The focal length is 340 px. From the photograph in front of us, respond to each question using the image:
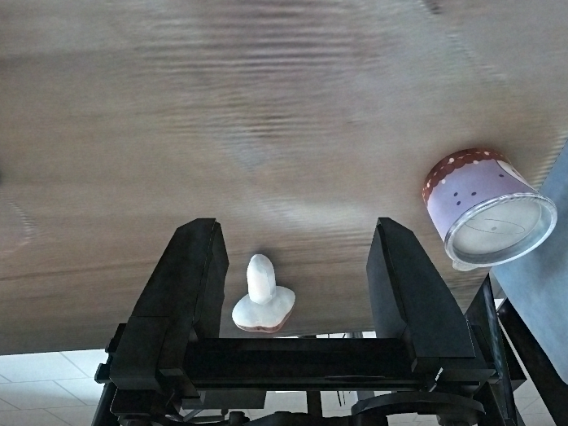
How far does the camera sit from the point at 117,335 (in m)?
0.089

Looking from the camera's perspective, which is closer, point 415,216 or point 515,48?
point 515,48

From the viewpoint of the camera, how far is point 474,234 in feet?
0.739

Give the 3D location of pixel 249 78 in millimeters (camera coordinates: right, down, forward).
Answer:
(-20, -79, 195)

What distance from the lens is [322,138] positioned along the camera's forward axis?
0.224 m

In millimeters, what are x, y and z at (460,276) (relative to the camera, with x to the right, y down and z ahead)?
(181, 65, 340)

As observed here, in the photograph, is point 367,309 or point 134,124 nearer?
point 134,124

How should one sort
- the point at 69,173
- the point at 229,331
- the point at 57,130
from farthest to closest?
the point at 229,331
the point at 69,173
the point at 57,130

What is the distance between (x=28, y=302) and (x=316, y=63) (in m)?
0.364

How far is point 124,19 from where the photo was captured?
0.173 metres

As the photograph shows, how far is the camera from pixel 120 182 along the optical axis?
0.246m

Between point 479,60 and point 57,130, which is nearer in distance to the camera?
point 479,60

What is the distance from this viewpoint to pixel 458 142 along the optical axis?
0.749 ft

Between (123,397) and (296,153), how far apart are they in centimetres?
17.9

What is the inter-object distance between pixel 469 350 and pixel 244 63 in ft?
0.571

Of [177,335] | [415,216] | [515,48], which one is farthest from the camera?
[415,216]

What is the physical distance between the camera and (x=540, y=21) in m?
0.176

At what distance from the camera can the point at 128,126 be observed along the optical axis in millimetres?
215

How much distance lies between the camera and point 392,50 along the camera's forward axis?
0.609 ft

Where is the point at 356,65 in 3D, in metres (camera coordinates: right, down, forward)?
(0.042, -0.085, 0.191)

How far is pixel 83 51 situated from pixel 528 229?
0.294m

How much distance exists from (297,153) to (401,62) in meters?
0.085

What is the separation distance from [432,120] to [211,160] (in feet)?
0.495
